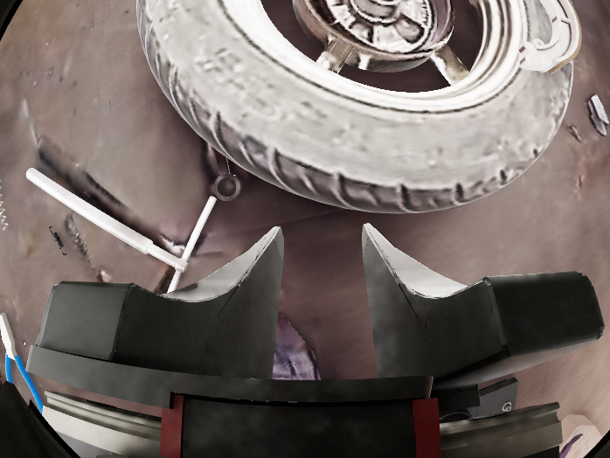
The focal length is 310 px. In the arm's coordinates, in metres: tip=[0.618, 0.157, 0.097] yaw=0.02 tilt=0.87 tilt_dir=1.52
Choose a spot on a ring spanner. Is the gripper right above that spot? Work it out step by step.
Ring spanner: pixel (225, 174)
Going straight down, the gripper lands at: (313, 207)
Gap right in the image: about -0.078 m
Gap up in the image: about 0.036 m
Image right, in the arm's axes = (cos(yaw), sin(yaw)) = (cos(0.02), sin(0.02)) = (1.000, 0.020)
Image up, in the arm's axes = (-sin(yaw), cos(yaw)) = (-0.020, 1.000)
Move = gap right * image right + gap up * image up = -0.078 * (1.000, 0.020) + 0.036 * (-0.020, 1.000) = (-0.079, 0.034) m
Goal = tip + move = (0.618, 0.157) + (-0.079, 0.034) = (0.539, 0.191) m
Distance to move = sqrt((-0.079)^2 + 0.034^2) = 0.086 m
Lined up (within 0.02 m)? 0.086 >= 0.02, so no
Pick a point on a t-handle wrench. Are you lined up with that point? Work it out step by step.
T-handle wrench: pixel (75, 202)
Going straight down, the gripper lands at: (313, 207)
Gap right in the image: about -0.255 m
Gap up in the image: about 0.025 m
Image right, in the arm's axes = (cos(yaw), sin(yaw)) = (cos(0.02), sin(0.02)) = (1.000, 0.020)
Image up, in the arm's axes = (-sin(yaw), cos(yaw)) = (-0.020, 1.000)
Move = gap right * image right + gap up * image up = -0.255 * (1.000, 0.020) + 0.025 * (-0.020, 1.000) = (-0.256, 0.020) m
Goal = tip + move = (0.618, 0.157) + (-0.256, 0.020) = (0.362, 0.177) m
Distance to move = sqrt((-0.256)^2 + 0.020^2) = 0.257 m
Lined up (within 0.02 m)? 0.257 >= 0.02, so no
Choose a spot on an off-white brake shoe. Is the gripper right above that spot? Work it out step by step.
Off-white brake shoe: pixel (556, 52)
Going straight down, the gripper lands at: (313, 207)
Gap right in the image: about 0.200 m
Gap up in the image: about 0.137 m
Image right, in the arm's axes = (cos(yaw), sin(yaw)) = (cos(0.02), sin(0.02)) = (1.000, 0.020)
Image up, in the arm's axes = (-sin(yaw), cos(yaw)) = (-0.020, 1.000)
Move = gap right * image right + gap up * image up = 0.200 * (1.000, 0.020) + 0.137 * (-0.020, 1.000) = (0.197, 0.141) m
Goal = tip + move = (0.618, 0.157) + (0.197, 0.141) = (0.815, 0.298) m
Distance to move = sqrt(0.197^2 + 0.141^2) = 0.242 m
Lined up (within 0.02 m)? 0.242 >= 0.02, so no
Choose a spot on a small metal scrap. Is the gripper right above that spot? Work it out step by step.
Small metal scrap: pixel (596, 106)
Going straight down, the gripper lands at: (313, 207)
Gap right in the image: about 0.379 m
Gap up in the image: about 0.142 m
Image right, in the arm's axes = (cos(yaw), sin(yaw)) = (cos(0.02), sin(0.02)) = (1.000, 0.020)
Image up, in the arm's axes = (-sin(yaw), cos(yaw)) = (-0.020, 1.000)
Move = gap right * image right + gap up * image up = 0.379 * (1.000, 0.020) + 0.142 * (-0.020, 1.000) = (0.376, 0.150) m
Goal = tip + move = (0.618, 0.157) + (0.376, 0.150) = (0.994, 0.307) m
Distance to move = sqrt(0.376^2 + 0.150^2) = 0.405 m
Lined up (within 0.02 m)? 0.405 >= 0.02, so no
